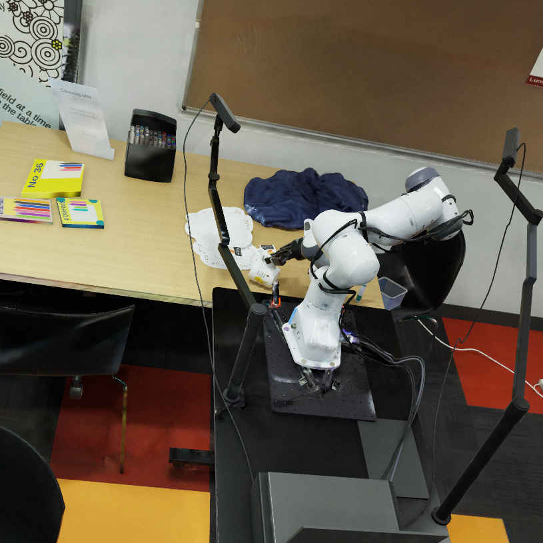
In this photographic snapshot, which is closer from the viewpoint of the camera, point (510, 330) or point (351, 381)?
point (351, 381)

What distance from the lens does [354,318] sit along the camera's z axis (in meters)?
2.48

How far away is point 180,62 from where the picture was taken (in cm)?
307.8

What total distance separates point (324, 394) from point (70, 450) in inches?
47.87

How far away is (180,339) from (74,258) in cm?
97.0

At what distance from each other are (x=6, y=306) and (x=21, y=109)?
2.869 feet

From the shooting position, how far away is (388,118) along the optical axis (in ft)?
10.70

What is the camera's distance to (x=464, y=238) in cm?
314.0

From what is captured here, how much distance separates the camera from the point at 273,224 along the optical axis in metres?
3.01

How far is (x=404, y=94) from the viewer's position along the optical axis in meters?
3.20

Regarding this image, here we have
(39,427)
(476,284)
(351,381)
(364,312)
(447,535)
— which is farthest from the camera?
(476,284)

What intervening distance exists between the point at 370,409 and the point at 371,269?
424mm

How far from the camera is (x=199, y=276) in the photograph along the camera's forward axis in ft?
8.85

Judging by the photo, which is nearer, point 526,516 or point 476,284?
point 526,516

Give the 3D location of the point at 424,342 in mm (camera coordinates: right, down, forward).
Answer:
(771, 360, 3850)

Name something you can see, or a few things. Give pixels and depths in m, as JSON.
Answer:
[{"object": "dark grey box", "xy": [349, 530], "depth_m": 1.488}, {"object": "black pen container", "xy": [148, 144], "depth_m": 3.025}, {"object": "crayon box", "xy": [90, 208], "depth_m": 2.814}, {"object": "doily", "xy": [238, 222], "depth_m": 2.954}]

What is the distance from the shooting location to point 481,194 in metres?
3.55

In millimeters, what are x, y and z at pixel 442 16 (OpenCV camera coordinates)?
(646, -961, 2996)
